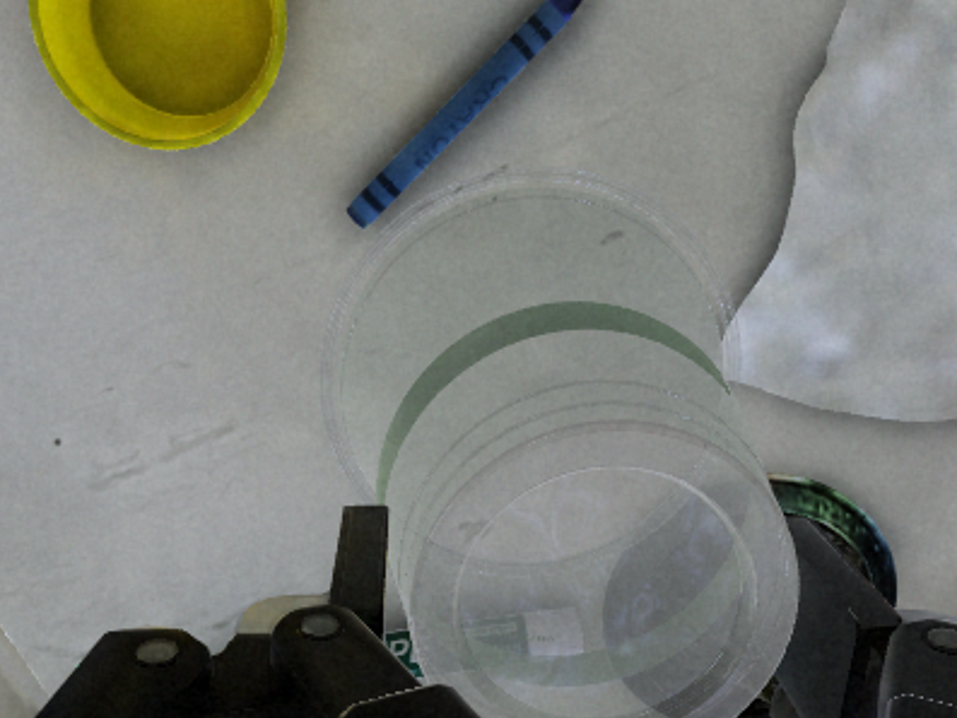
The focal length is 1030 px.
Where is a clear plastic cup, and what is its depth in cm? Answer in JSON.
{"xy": [524, 369], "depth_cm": 14.4}
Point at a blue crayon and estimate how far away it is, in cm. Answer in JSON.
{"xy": [418, 148], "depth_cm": 26.9}
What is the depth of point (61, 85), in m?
0.24
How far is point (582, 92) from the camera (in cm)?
27.1
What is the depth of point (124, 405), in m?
0.31
